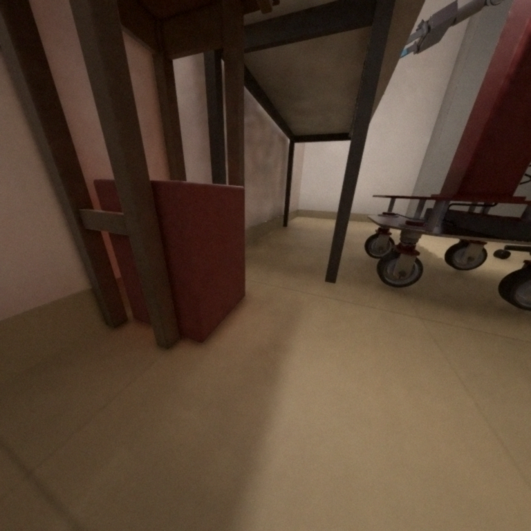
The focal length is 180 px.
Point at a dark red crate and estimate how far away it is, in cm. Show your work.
Location: (206, 229)
Edges: (197, 182), (200, 342)
Span in the image = √((200 - 197)² + (342 - 182)²) = 160 px
True span ≈ 32.2 cm
Distance = focal length × true span / span in the image = 180 × 32.2 / 160 = 36.2 cm
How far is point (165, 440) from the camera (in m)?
0.245
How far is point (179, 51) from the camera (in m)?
0.419
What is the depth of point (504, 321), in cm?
51.9
